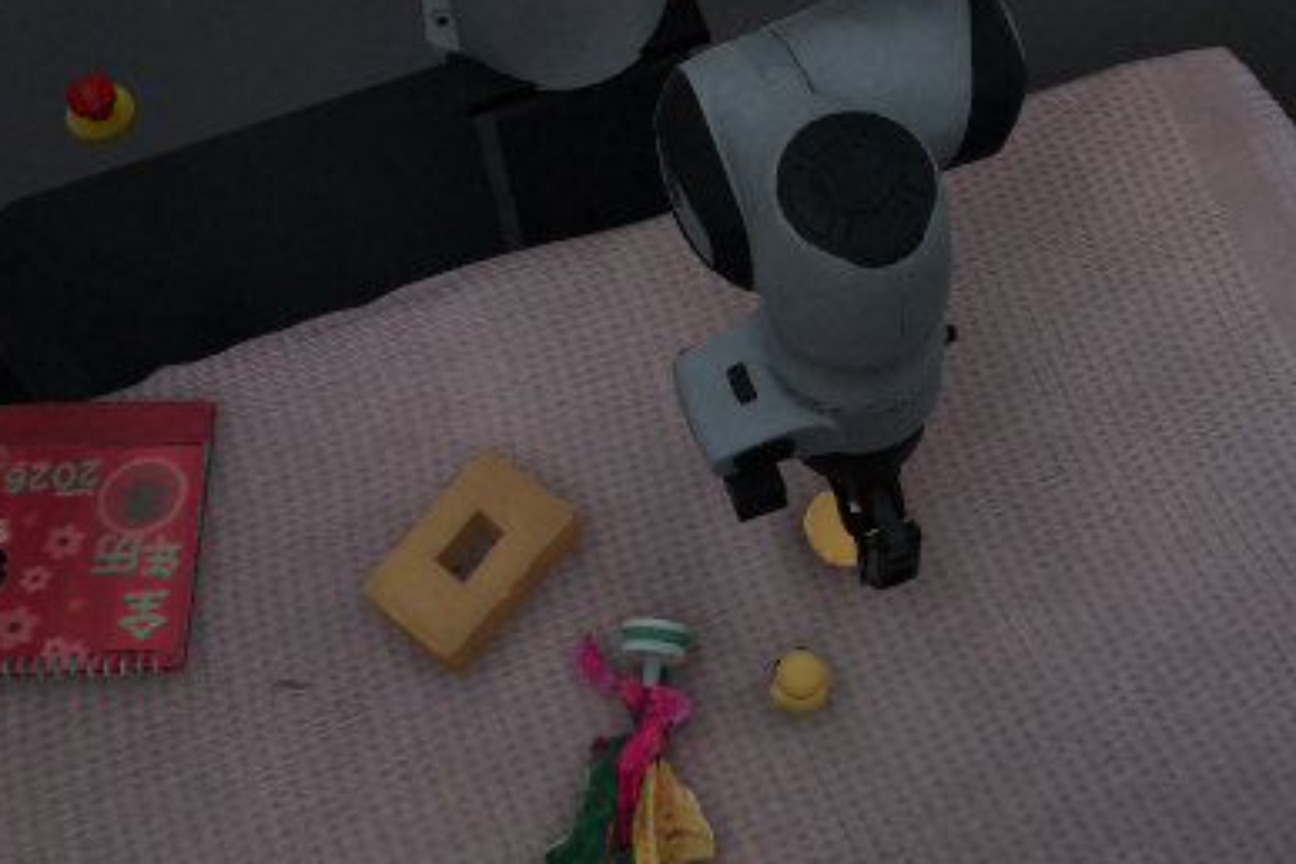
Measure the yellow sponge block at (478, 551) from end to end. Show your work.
True size ≈ 11.7 cm
Endpoints: (405, 635), (540, 482)
Size in pixels = √((540 - 405)² + (635 - 482)²) = 204 px
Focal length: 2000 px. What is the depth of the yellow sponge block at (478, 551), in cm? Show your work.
Depth = focal length · true size / size in pixels = 2000 · 11.7 / 204 = 114.7 cm
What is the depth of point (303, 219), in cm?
195.7
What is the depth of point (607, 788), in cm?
108.8
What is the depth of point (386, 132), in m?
2.004
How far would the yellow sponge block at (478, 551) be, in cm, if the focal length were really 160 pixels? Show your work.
Depth = focal length · true size / size in pixels = 160 · 11.7 / 204 = 9.2 cm
